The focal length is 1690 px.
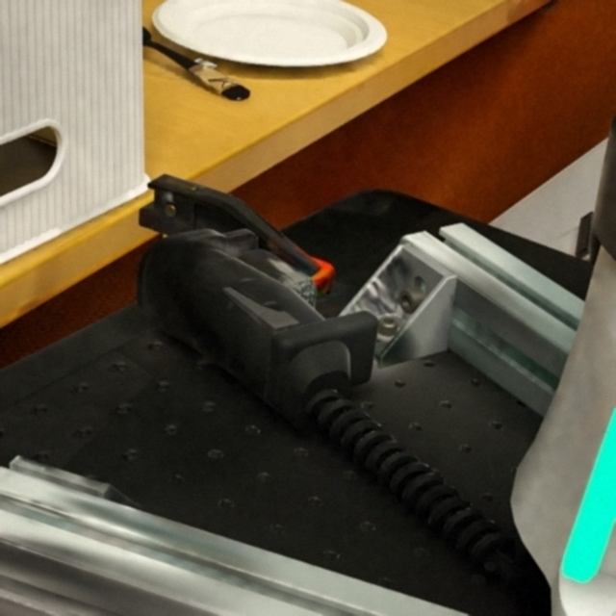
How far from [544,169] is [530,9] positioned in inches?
5.50

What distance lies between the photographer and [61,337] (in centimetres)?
139.8

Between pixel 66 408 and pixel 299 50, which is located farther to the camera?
pixel 299 50

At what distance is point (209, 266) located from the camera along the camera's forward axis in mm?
759

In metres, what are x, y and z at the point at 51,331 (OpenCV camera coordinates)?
(-0.213, 0.020, 1.407)

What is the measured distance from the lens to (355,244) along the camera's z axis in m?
0.92

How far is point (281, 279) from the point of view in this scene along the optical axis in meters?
0.76

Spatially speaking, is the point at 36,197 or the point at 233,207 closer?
the point at 233,207

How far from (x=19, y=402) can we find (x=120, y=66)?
0.29 metres

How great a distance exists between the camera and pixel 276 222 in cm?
159.7

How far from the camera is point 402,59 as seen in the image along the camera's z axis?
1262 millimetres

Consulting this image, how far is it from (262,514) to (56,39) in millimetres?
343

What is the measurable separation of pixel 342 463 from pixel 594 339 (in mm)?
199

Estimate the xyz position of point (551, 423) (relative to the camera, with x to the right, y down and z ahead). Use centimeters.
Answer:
(8.1, 3.8, 56.1)

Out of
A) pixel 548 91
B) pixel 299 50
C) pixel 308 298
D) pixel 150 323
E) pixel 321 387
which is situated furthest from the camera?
pixel 548 91

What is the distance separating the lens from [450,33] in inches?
52.26

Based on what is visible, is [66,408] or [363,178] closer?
[66,408]

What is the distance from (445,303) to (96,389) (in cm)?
16.5

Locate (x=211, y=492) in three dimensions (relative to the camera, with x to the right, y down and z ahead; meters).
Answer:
(-0.039, 0.074, 0.678)

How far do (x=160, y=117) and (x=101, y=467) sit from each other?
467 mm

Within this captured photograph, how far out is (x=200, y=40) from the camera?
120.4 centimetres

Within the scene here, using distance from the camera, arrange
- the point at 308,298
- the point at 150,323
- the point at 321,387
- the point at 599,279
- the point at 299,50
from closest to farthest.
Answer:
the point at 599,279 < the point at 321,387 < the point at 308,298 < the point at 150,323 < the point at 299,50

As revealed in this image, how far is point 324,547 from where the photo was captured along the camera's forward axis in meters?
0.65
